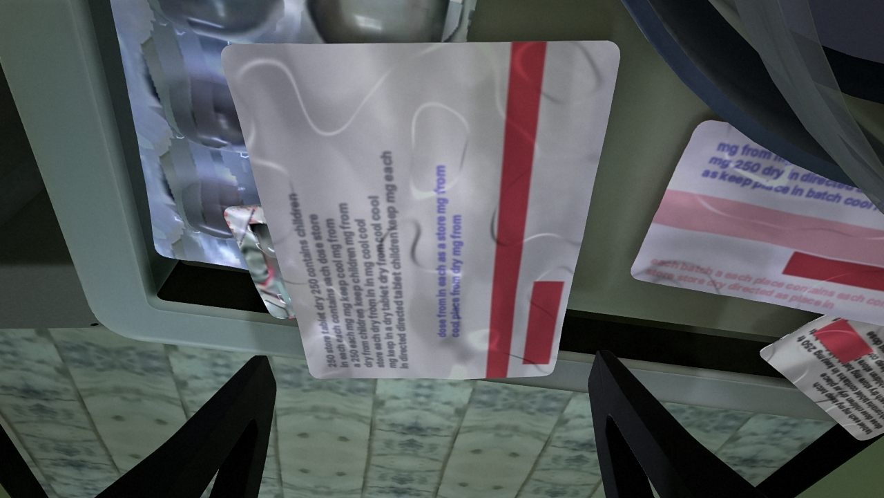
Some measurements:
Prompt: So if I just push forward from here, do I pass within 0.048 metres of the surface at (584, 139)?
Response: No.

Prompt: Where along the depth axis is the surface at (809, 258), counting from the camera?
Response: 0.119 metres.

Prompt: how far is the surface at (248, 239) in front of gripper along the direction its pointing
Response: 0.014 metres.

